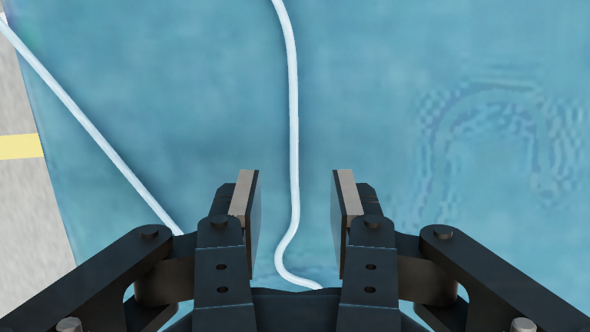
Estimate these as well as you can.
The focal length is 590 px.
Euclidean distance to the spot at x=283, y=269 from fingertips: 9.2 centimetres
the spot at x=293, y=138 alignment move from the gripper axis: 0.1 centimetres left and 0.1 centimetres up
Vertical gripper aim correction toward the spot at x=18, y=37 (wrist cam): up
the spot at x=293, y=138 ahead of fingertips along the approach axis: 6.2 centimetres
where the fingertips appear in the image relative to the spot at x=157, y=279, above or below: above
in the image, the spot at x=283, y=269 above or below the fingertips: below
